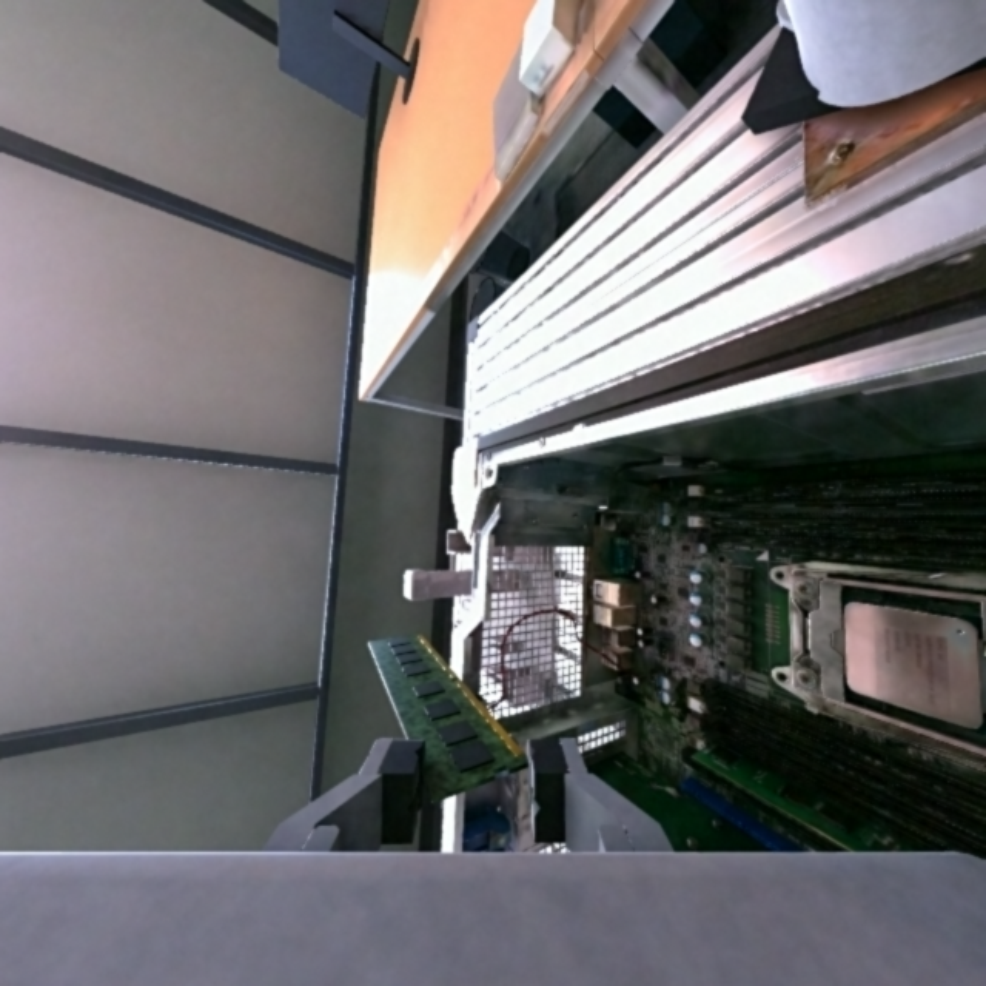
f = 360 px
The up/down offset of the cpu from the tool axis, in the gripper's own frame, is 0.014 meters up.
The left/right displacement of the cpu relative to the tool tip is 0.191 meters right.
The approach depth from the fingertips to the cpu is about 0.037 meters.
